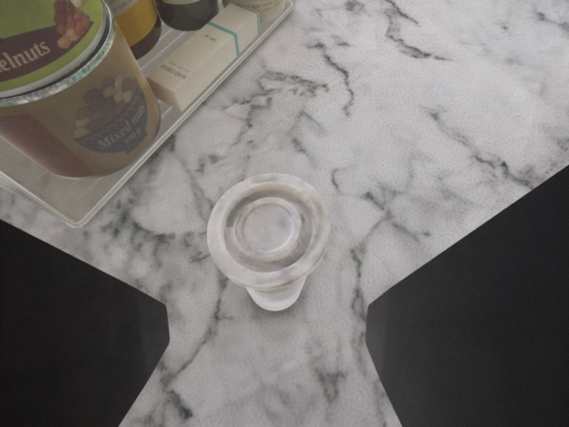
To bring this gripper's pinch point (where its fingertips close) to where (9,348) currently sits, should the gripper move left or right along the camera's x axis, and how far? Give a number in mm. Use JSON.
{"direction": "left", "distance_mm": 29}

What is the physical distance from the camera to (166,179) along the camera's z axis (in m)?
0.186

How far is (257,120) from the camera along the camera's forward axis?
0.206 metres

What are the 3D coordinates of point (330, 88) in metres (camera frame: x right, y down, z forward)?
(0.035, -0.093, 0.219)

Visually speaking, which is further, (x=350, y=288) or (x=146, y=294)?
(x=350, y=288)

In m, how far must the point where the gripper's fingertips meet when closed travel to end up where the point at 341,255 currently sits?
0.095

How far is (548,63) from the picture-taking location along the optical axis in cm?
23.3

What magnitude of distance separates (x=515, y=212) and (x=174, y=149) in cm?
19.6

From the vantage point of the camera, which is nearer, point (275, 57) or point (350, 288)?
point (350, 288)

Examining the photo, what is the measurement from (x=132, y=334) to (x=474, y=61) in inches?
11.43

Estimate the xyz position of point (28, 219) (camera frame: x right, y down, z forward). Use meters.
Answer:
(-0.152, 0.004, 0.174)

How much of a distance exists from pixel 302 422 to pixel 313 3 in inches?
12.17

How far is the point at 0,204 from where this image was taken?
0.582ft

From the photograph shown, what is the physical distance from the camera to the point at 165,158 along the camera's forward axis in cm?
19.2

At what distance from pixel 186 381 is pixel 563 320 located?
6.03 inches

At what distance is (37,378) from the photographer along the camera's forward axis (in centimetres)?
3.9

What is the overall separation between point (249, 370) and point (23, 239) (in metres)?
0.130

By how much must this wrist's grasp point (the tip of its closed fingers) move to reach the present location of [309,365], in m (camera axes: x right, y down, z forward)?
(0.017, 0.045, 0.065)

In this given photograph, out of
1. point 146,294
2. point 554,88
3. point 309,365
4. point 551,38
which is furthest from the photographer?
point 551,38

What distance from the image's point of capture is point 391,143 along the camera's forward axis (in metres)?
0.199

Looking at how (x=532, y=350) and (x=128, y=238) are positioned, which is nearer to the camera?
(x=532, y=350)

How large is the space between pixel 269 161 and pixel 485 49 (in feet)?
0.672

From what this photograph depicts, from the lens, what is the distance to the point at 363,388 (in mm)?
141

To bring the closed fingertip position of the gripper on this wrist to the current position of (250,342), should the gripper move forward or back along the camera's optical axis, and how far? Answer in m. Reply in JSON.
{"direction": "forward", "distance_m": 0.068}

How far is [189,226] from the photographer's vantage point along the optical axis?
0.173 meters

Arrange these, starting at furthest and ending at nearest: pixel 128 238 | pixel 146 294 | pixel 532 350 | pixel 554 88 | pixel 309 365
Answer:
pixel 554 88 > pixel 128 238 > pixel 309 365 > pixel 146 294 > pixel 532 350

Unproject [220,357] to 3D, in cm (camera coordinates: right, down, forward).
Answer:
(-3.2, 7.1, 14.5)
